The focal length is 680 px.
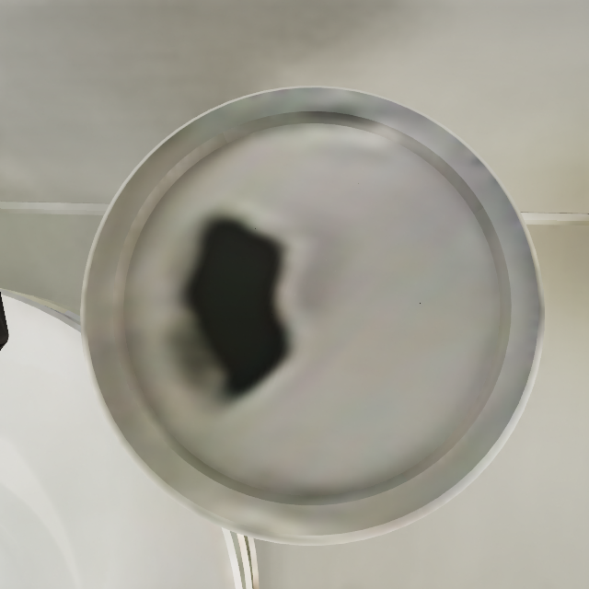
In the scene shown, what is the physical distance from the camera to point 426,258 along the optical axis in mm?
83

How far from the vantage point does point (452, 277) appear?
3.27 inches

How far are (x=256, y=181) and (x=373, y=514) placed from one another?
0.139ft

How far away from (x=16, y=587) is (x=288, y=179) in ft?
0.425

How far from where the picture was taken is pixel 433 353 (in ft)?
0.266

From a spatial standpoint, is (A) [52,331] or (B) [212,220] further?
(A) [52,331]

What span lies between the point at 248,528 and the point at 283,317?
0.081 ft

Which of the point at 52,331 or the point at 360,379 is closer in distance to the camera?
the point at 360,379

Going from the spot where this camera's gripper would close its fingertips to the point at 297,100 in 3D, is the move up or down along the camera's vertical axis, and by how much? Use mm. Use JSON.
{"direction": "up", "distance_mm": 20}

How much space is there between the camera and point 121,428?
7.9 centimetres

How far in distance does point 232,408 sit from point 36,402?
96 mm

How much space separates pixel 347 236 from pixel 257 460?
0.029m

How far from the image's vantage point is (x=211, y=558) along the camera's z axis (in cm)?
14.3

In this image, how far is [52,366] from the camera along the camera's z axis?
0.156 metres

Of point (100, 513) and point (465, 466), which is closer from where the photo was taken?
point (465, 466)

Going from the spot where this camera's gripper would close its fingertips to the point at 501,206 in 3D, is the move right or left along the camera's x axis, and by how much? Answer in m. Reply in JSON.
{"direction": "right", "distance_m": 0.023}

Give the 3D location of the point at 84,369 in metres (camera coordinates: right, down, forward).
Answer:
(-0.047, 0.017, 0.153)

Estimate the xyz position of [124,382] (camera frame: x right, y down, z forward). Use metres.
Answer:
(-0.020, 0.010, 0.080)

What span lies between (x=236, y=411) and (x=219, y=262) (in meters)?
0.018

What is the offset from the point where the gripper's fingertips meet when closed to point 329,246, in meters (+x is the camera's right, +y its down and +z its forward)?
(0.002, -0.002, -0.009)

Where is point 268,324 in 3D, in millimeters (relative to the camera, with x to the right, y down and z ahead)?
(-3, 4, 82)

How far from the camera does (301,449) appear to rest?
3.13 inches

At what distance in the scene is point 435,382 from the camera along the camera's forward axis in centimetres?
8.1

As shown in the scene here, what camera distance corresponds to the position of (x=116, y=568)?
0.512 ft

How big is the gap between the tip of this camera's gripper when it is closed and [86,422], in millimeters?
88
